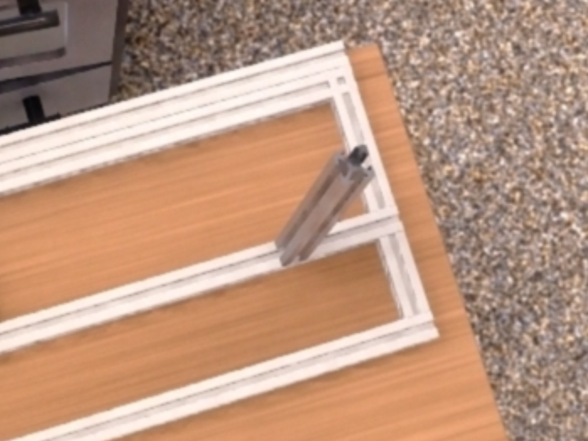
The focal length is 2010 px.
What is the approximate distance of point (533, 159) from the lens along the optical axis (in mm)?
2072

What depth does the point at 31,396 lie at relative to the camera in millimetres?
1448

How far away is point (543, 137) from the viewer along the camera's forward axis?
6.815 ft

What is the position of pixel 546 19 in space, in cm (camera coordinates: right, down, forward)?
(26.5, -21.1, 209.9)

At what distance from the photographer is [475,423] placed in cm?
148.2

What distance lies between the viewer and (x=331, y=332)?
1.48 metres

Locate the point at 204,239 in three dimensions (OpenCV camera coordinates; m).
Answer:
(-0.066, 0.014, 1.482)

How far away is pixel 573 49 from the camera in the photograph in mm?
2097

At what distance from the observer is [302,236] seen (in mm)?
1338

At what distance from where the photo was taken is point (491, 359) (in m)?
2.03

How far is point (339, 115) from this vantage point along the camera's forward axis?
1489 millimetres
